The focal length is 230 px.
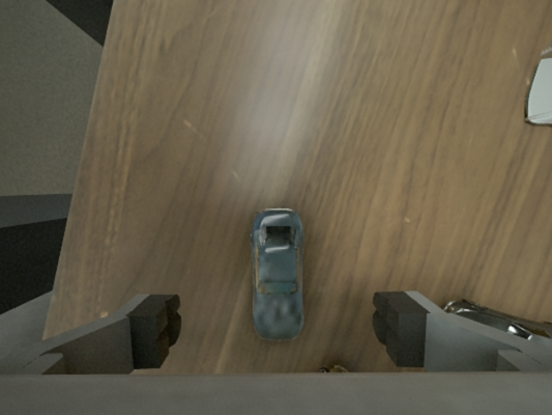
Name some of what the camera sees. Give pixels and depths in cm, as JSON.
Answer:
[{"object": "blue toy car", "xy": [286, 258], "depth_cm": 11.0}]

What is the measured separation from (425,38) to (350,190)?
8.7 centimetres

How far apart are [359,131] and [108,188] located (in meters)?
0.145

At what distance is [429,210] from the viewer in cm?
12.9

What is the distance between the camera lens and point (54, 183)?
3.229 ft

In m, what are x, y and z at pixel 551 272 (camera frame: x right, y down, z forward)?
(0.157, 0.037, 0.133)

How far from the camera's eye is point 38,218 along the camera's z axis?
0.358 m

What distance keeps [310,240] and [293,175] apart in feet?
0.124

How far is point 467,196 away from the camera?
0.422ft

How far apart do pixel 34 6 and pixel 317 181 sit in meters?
1.537

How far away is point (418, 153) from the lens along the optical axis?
0.126 m

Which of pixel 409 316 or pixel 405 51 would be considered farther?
pixel 405 51

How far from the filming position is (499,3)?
0.119 meters

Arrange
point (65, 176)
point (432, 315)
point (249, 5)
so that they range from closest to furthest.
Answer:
1. point (432, 315)
2. point (249, 5)
3. point (65, 176)

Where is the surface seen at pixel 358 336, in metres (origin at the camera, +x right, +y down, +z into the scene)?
(0.049, 0.077, 0.136)

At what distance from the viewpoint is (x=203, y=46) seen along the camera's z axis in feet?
0.393

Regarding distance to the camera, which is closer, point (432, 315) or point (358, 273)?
point (432, 315)

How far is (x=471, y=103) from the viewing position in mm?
124
